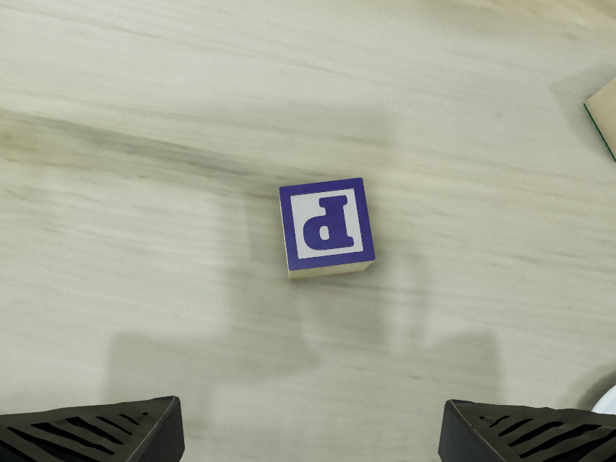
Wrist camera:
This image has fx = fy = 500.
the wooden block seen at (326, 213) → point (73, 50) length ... 13.4 centimeters
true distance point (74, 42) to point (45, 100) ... 2.9 centimeters
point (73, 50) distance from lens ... 21.0 centimeters
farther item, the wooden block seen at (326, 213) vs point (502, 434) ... The wooden block seen at (326, 213)
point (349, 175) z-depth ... 20.3 centimeters
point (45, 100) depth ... 20.5 centimeters
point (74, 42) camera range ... 21.1 centimeters
